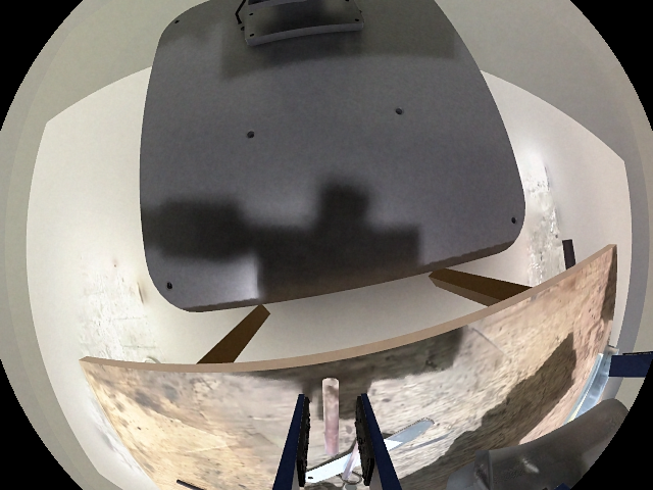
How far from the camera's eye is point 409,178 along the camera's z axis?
245 millimetres

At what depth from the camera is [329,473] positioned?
13.4 centimetres

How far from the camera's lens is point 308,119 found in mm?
243

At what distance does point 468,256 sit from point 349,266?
0.144 m

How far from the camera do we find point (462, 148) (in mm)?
245

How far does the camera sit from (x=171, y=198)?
0.243 metres

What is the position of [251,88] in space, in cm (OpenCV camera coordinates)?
(-9.4, -19.5, 24.2)

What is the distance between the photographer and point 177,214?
0.243 m

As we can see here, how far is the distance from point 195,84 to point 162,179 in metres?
0.142

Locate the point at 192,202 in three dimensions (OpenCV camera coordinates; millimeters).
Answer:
(-156, -49, 243)

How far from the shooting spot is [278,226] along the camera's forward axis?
24.4 centimetres

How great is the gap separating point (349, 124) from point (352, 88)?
5.3 cm

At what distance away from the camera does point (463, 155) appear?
0.245m

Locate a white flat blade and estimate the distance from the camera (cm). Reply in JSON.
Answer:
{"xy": [317, 474], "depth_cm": 13.5}

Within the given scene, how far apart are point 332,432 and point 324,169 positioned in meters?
0.238
